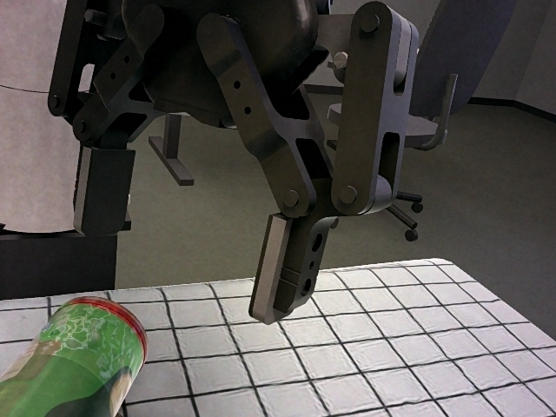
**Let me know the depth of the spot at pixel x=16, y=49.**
46.4 cm.

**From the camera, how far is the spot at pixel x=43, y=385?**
26.2 cm.

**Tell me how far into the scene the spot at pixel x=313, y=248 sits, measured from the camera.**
17.4 cm.

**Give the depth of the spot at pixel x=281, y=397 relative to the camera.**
38.9 cm.

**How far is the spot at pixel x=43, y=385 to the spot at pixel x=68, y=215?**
30.4 cm.

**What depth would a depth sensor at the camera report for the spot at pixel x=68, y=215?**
53.8 cm.

